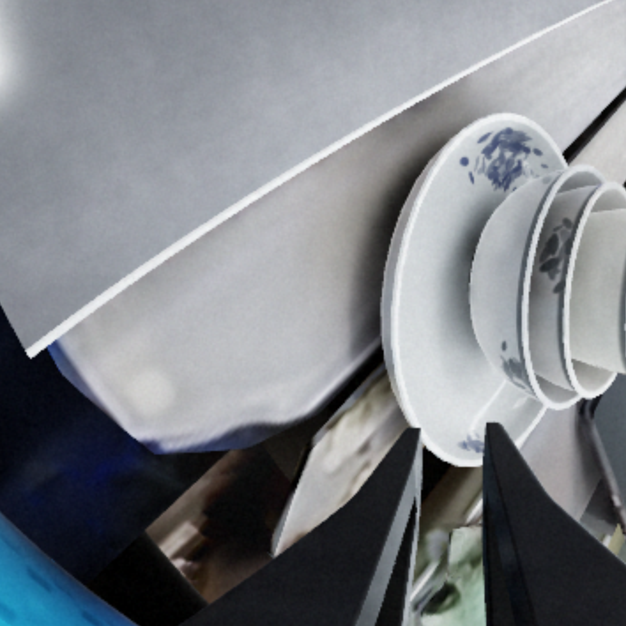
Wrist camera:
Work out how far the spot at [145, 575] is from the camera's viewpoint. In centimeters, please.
40.1 cm or so.
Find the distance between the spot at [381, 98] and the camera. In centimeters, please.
I'd estimate 13.3 cm.
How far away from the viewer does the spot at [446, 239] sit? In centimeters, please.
I'd say 20.9 cm.
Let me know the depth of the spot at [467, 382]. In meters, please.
Close to 0.235 m.
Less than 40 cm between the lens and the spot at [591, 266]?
yes
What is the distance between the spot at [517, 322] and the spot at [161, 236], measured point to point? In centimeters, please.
Best guess: 12.8 cm.
